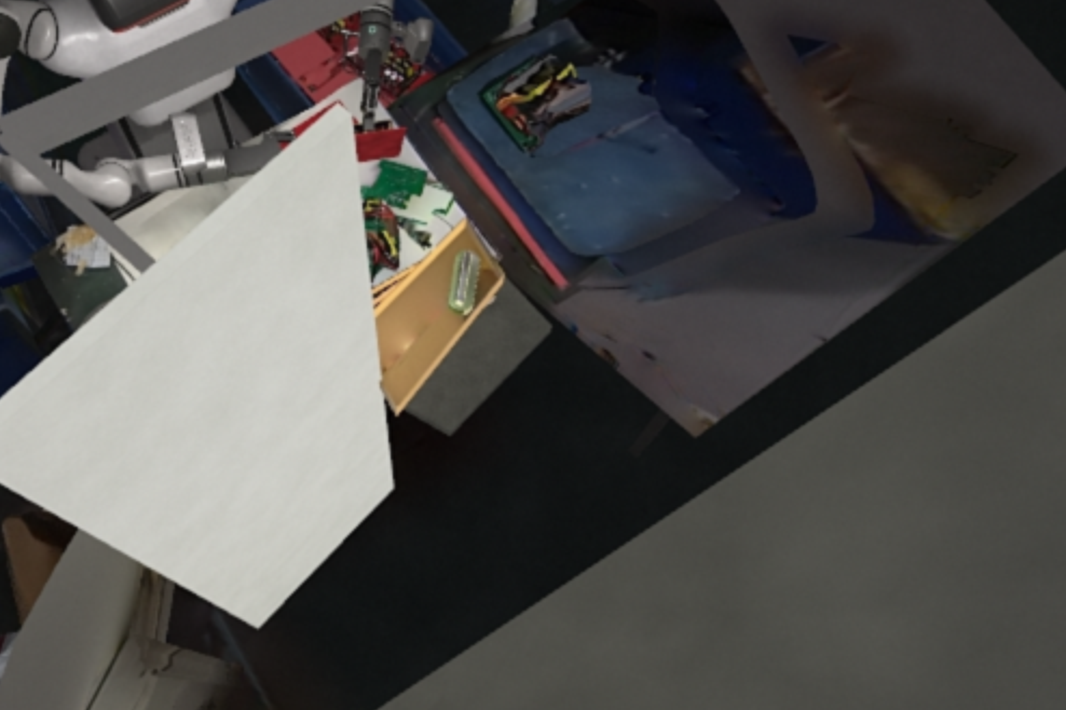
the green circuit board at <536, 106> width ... 19 cm
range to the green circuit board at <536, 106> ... 201 cm
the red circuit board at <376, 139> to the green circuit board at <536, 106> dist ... 42 cm
